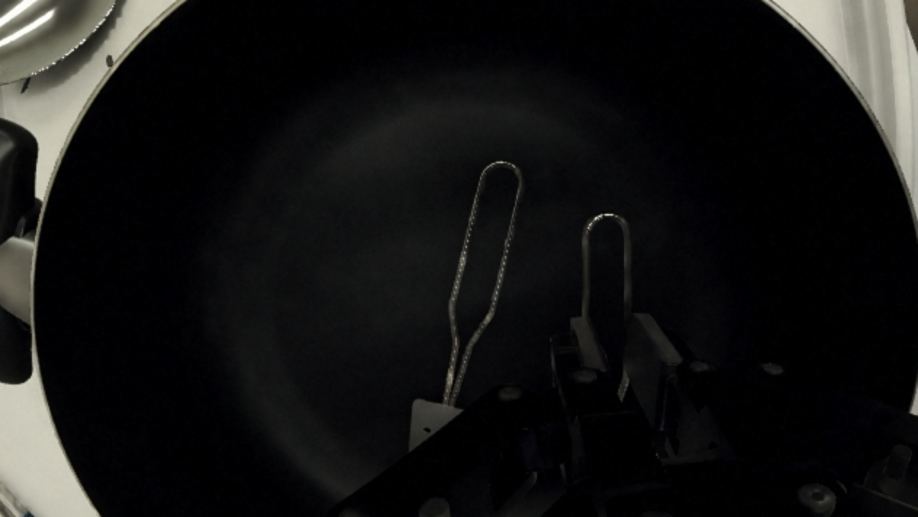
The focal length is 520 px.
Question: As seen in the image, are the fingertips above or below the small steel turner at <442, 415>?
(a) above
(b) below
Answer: a

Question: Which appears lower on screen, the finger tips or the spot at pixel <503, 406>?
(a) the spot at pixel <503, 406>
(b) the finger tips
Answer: a

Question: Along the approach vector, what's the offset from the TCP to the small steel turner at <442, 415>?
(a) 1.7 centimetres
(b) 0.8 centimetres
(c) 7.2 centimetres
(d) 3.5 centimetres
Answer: d

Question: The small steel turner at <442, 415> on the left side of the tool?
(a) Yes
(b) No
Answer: a

